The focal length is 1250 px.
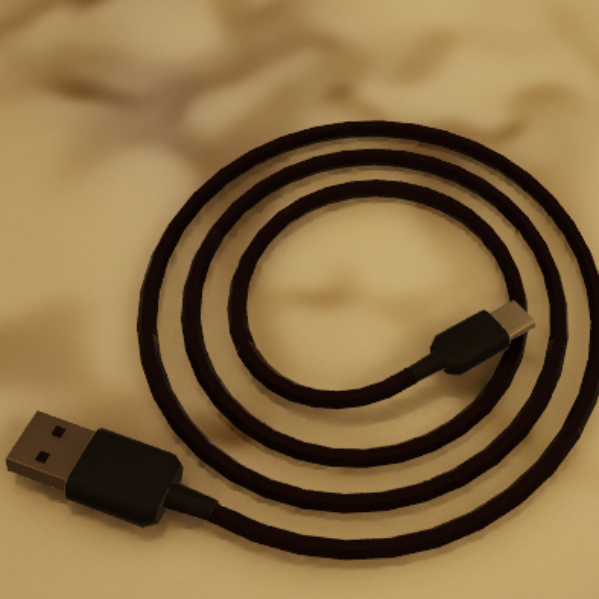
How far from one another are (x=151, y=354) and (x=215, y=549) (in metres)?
0.04

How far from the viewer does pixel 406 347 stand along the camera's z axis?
272 mm

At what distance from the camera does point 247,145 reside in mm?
310

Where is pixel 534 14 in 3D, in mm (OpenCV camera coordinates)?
(67, -81, 350)

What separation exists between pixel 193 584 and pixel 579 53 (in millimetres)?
186

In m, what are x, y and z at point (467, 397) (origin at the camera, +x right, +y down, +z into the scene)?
(0.036, 0.021, 0.265)

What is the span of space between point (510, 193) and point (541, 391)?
0.204ft

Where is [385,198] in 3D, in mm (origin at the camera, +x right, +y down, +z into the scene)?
(21, -24, 301)

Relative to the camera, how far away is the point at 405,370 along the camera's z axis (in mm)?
257

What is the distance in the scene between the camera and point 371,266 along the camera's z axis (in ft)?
0.94

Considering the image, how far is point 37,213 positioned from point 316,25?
98 millimetres

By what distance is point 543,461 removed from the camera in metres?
0.25

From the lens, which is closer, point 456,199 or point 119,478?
point 119,478

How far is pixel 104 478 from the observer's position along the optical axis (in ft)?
0.78

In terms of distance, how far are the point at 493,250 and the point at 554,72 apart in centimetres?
7.3

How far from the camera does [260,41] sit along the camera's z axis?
1.101 ft

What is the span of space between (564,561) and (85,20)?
192 mm

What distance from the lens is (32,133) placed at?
1.015 ft

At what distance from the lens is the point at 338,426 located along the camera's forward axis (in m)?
0.26
